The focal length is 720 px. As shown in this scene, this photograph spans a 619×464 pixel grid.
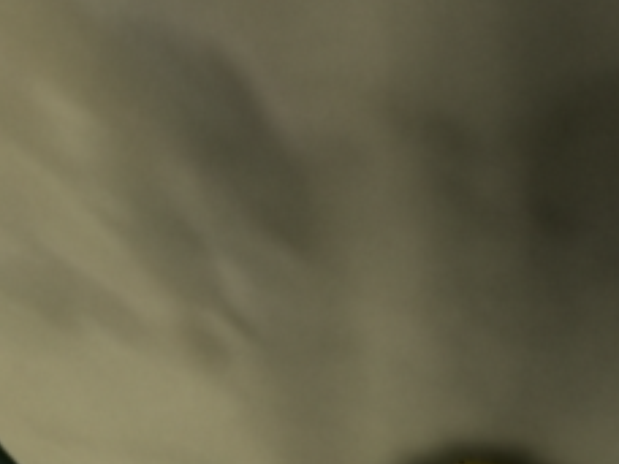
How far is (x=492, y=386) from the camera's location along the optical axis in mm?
81

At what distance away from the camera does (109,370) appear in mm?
113

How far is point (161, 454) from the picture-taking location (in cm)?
12.1

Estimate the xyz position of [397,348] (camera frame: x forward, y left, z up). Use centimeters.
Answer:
(8.5, -1.1, -1.4)

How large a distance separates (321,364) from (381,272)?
0.019 metres

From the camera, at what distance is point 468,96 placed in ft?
0.211

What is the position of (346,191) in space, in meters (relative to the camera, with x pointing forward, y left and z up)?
(0.076, -0.004, 0.004)

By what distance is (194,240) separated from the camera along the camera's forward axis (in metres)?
0.089

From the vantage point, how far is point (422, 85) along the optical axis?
0.066 m

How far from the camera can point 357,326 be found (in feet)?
0.281

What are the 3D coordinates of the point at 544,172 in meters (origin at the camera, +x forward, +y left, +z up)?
(0.065, -0.021, 0.006)

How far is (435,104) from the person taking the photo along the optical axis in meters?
0.066

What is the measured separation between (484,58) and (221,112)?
0.092 feet

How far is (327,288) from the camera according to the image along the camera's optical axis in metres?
0.084
